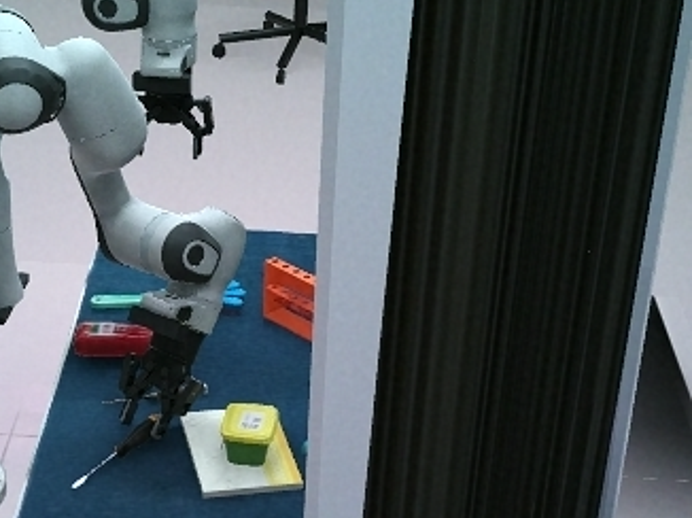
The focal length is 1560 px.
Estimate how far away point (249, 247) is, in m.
2.940
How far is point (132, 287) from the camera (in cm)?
279.4
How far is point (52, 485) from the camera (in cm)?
225.2
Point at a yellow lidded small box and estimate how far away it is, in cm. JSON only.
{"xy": [236, 429], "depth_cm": 225.9}
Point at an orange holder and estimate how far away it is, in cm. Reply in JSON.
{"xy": [272, 296], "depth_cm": 269.3}
